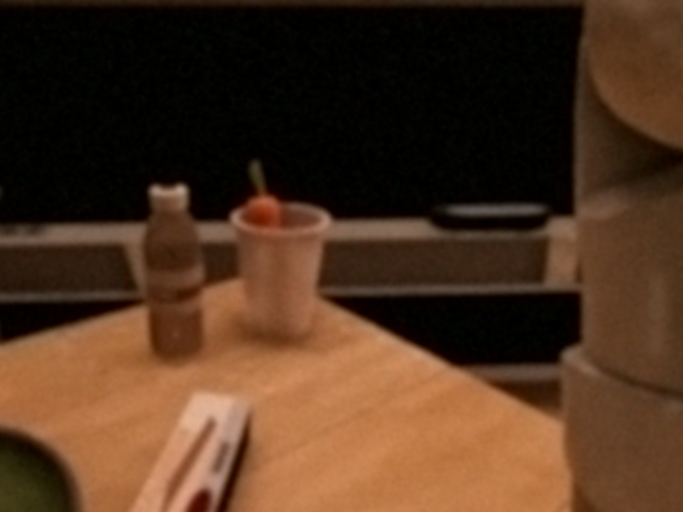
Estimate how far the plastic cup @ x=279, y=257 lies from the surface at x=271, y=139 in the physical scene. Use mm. 570
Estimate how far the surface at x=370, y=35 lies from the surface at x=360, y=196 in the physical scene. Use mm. 303
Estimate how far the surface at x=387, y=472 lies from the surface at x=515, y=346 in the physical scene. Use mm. 1020
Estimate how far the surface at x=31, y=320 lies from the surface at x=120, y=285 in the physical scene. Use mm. 302
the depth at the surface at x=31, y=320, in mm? 1039
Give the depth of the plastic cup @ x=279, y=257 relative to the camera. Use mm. 519
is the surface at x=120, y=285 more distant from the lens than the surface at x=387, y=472 yes
